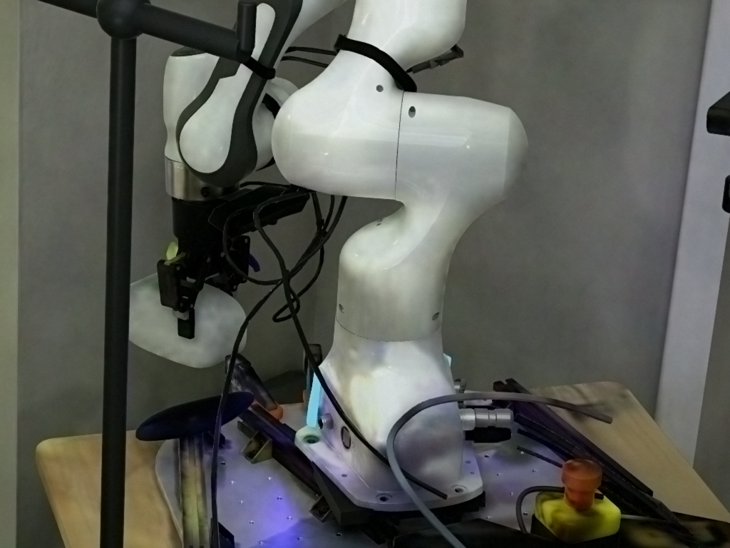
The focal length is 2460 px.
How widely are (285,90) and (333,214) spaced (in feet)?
1.960

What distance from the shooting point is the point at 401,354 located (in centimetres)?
251.2

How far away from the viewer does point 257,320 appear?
3.403m

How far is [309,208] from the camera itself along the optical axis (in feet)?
11.156

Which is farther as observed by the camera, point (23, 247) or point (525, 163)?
point (23, 247)

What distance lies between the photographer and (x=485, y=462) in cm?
263.6

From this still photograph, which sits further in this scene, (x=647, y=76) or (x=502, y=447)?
(x=647, y=76)

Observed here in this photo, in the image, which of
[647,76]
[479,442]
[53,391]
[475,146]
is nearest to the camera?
[475,146]

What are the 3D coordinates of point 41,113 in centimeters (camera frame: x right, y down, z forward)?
(-39.0, -19.4, 296.8)

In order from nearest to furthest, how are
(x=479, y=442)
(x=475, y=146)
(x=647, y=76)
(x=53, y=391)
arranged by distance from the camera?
(x=475, y=146), (x=479, y=442), (x=647, y=76), (x=53, y=391)

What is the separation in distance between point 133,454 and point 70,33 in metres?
0.593

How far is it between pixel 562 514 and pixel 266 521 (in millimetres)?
302

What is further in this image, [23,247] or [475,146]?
[23,247]

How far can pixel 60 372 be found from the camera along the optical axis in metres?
3.150

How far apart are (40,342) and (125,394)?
890 millimetres

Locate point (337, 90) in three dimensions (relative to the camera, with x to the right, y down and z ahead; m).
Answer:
(-0.027, -0.181, 2.429)

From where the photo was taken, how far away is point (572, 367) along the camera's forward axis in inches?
124.75

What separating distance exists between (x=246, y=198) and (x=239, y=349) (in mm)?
216

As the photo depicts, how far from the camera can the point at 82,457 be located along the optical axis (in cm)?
261.7

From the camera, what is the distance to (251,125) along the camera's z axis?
8.975 ft

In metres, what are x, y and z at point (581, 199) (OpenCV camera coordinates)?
(0.271, -0.093, 3.079)

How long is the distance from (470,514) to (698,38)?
0.687m

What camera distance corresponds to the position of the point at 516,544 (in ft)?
8.032
